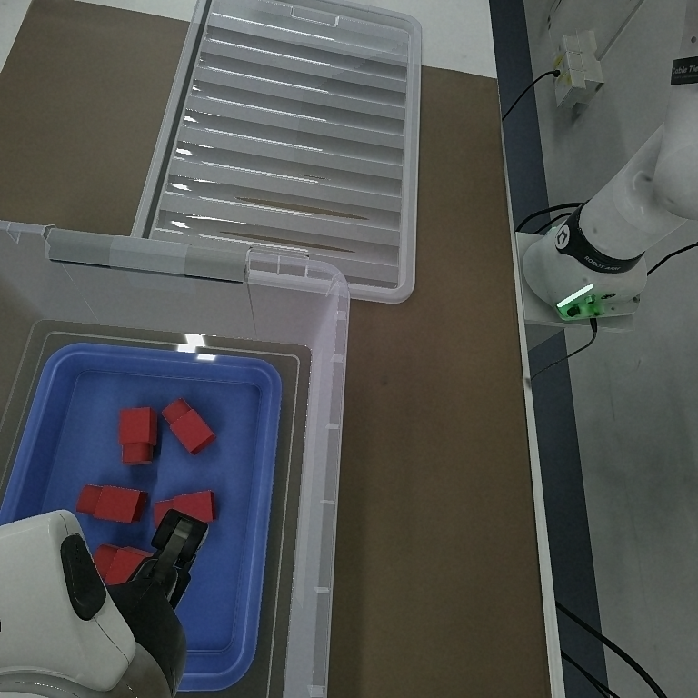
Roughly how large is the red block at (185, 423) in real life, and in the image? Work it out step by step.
Physical size ≈ 6.4 cm
Edge pixels: (170, 404), (204, 447)
Size in the image = √((204 − 170)² + (447 − 404)²) = 55 px
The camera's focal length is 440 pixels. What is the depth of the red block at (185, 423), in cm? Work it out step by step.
Depth = focal length × physical size ÷ size in the image = 440 × 6.4 ÷ 55 = 51.2 cm
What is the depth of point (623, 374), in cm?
125.6
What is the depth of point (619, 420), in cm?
125.2
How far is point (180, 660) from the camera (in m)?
0.224
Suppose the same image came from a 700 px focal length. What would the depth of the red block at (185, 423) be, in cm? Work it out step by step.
Depth = focal length × physical size ÷ size in the image = 700 × 6.4 ÷ 55 = 81.5 cm
